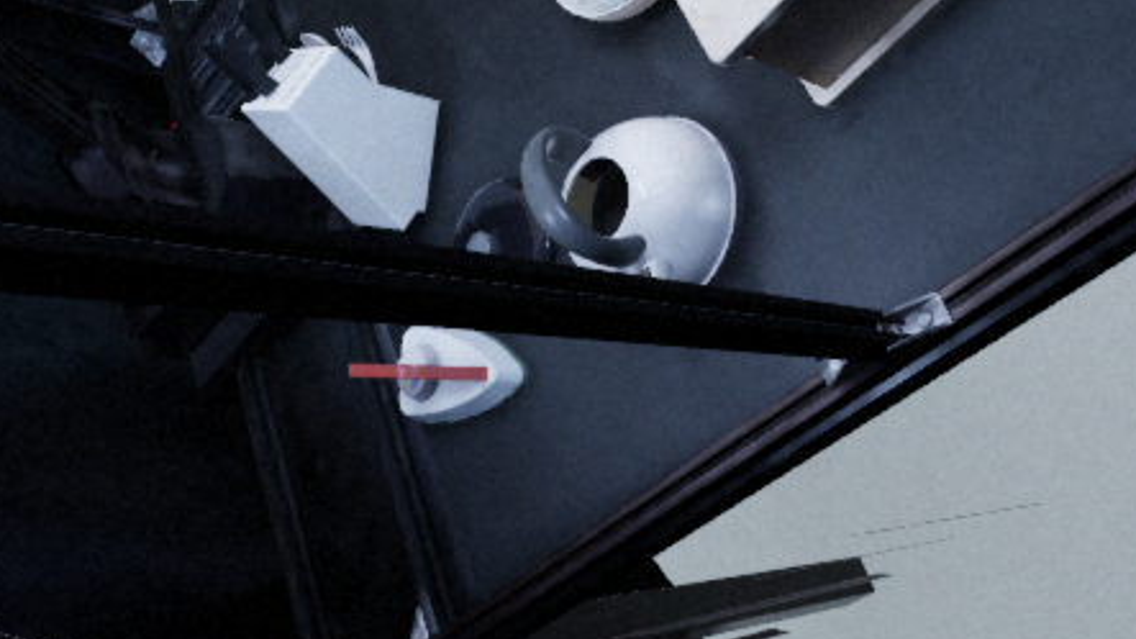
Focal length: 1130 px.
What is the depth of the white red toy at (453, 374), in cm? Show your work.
True size ≈ 13.4 cm
Edges: (349, 374), (528, 374)
Size in the image = 528 − 349 = 179 px
Depth = focal length × true size / size in the image = 1130 × 13.4 / 179 = 84.6 cm
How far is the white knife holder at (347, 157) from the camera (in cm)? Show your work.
True size ≈ 14.5 cm
Edges: (289, 56), (428, 194)
Size in the image = √((428 − 289)² + (194 − 56)²) = 196 px
Depth = focal length × true size / size in the image = 1130 × 14.5 / 196 = 83.6 cm
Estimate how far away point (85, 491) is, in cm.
92.1
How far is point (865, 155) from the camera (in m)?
0.639
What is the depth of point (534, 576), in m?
0.768
